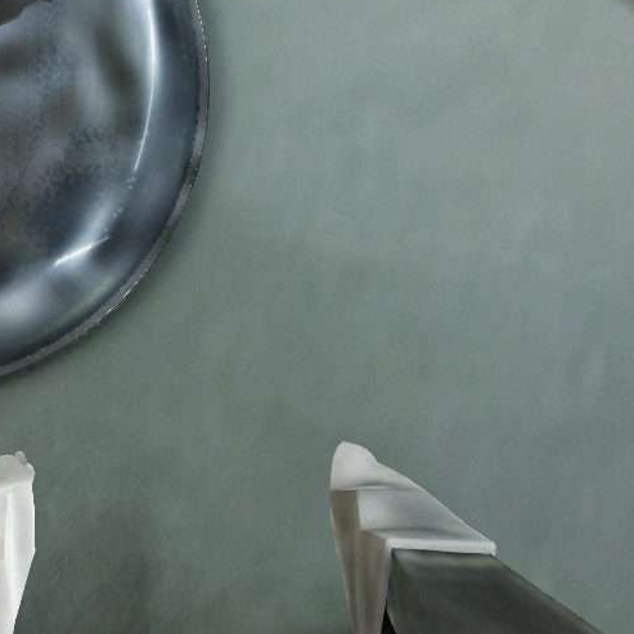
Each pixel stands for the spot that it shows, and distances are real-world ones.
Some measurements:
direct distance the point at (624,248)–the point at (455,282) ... 34 mm.
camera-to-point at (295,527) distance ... 208 mm.
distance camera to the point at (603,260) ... 211 mm.
